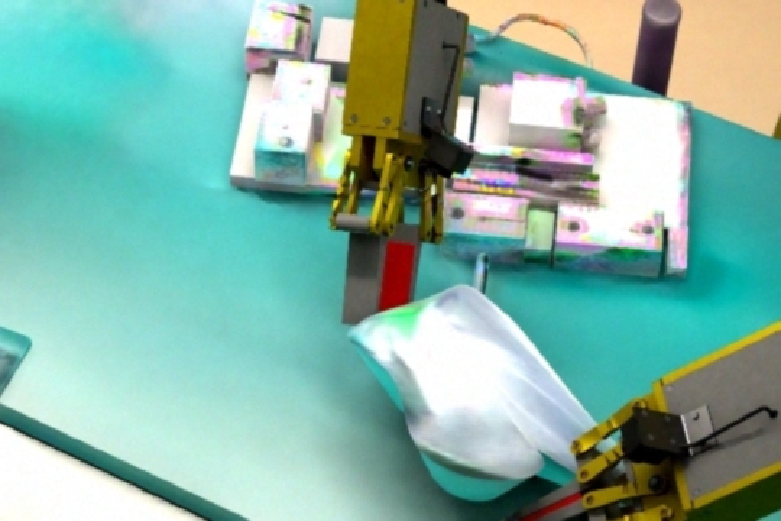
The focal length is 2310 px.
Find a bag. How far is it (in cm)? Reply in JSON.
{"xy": [515, 433], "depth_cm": 138.5}
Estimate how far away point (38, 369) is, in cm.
155.4
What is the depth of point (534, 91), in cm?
162.9
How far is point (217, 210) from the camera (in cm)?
163.2
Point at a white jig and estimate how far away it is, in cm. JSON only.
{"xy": [512, 193], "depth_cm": 160.6}
